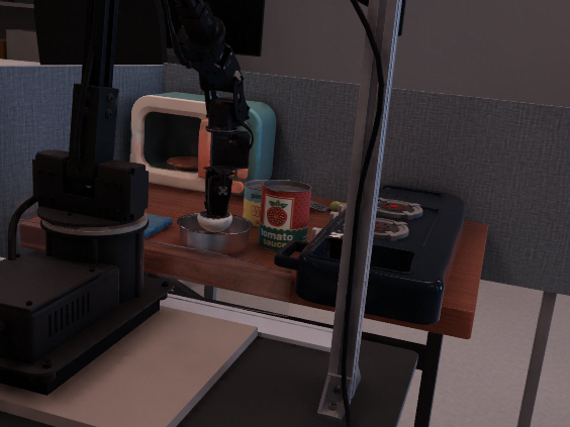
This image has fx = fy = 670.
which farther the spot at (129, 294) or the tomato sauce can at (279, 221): tomato sauce can at (279, 221)
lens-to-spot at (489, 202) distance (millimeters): 1088
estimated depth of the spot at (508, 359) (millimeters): 2209
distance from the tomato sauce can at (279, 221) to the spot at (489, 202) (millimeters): 412
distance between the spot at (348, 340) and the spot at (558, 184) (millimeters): 669
